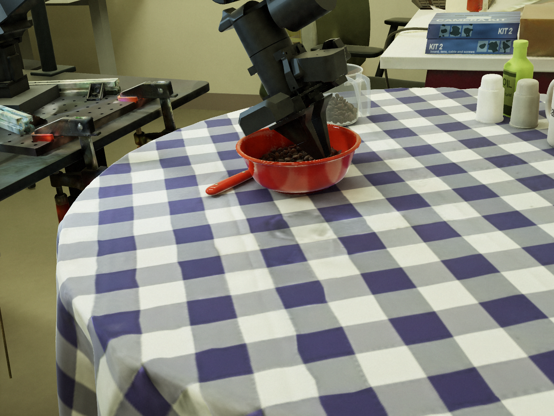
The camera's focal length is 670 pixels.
Seen from the camera, the white shaker @ 494,87 lies at a depth of 103.3 cm.
Comparing how far the blue carton @ 453,49 and the spot at 130,329 are from the camera, the farther is the blue carton @ 453,49.
Between the grey shaker @ 520,108 and the red bowl @ 285,183, the lens is nearest to the red bowl.
